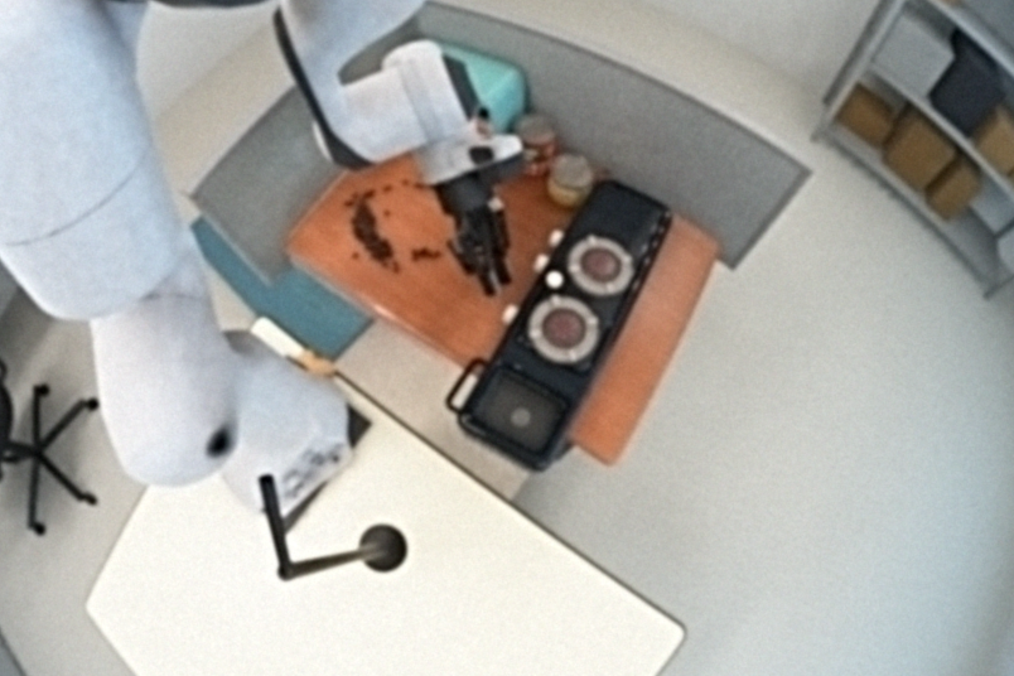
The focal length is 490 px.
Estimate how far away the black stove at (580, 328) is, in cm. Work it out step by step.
Actual size ~ 13.7 cm
Endpoints: (524, 296), (614, 348)
Size in pixels = sqrt((614 - 524)**2 + (348 - 296)**2) = 104 px
Depth = focal length * actual size / size in pixels = 490 * 13.7 / 104 = 64.5 cm
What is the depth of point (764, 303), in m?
1.38
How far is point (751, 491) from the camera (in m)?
1.24
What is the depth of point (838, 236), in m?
1.42
